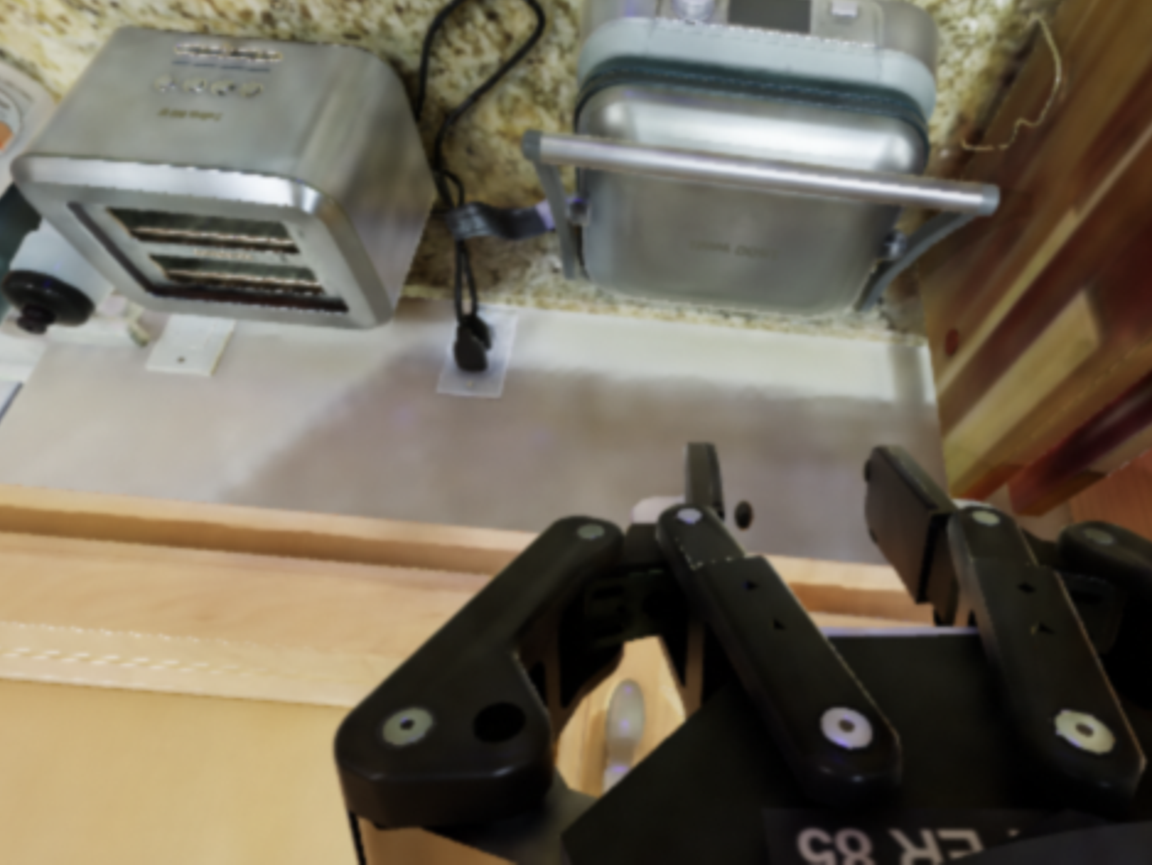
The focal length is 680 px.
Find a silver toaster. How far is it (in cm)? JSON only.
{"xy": [151, 153], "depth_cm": 52.2}
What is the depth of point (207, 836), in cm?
25.4
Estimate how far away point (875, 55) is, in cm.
52.4
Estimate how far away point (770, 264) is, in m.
0.61
